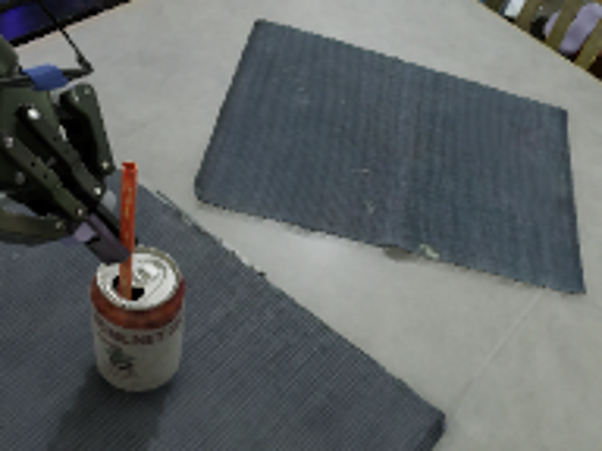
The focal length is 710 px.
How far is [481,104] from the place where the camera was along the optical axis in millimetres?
927

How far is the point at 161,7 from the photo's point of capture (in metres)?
0.937

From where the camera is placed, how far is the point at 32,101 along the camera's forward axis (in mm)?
454

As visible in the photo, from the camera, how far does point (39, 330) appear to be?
621mm

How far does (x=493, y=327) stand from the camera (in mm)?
696

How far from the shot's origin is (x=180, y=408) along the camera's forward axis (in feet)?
1.941

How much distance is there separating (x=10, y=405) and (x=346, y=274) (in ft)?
1.024

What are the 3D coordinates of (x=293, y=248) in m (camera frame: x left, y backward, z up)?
(0.001, -0.722, -0.027)

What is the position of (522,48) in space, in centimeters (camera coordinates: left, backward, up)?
(-33.8, -103.8, 26.1)

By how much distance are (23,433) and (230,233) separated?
0.849 feet

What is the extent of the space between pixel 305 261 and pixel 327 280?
30mm

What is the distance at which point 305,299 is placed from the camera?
0.684 m

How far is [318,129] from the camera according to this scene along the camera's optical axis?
0.838 meters

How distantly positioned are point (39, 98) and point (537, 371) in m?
0.495

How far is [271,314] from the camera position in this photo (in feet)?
2.177

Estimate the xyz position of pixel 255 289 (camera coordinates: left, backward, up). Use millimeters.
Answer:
(37, -679, -64)
